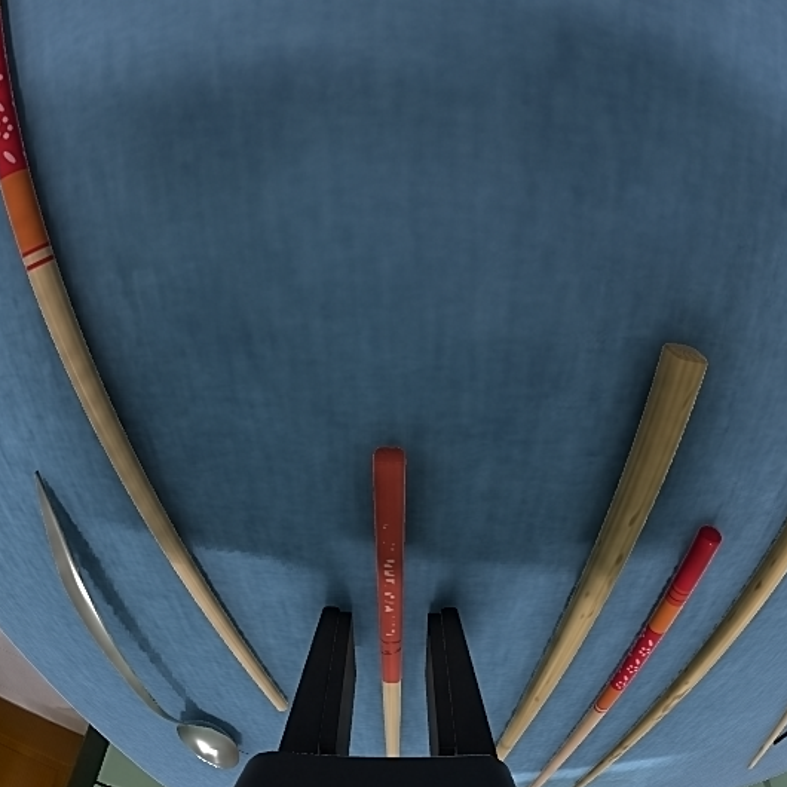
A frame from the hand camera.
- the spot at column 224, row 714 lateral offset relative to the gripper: 6.5 cm left
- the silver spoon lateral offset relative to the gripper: 7.3 cm left
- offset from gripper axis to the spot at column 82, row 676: 13.0 cm left / 5.6 cm down
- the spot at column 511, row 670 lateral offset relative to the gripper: 3.6 cm right
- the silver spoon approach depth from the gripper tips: 2.7 cm
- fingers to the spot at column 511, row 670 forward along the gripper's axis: 0.8 cm
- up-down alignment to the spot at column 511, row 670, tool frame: 2.0 cm down
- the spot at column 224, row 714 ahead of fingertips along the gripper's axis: 2.4 cm
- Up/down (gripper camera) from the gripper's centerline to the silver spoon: down
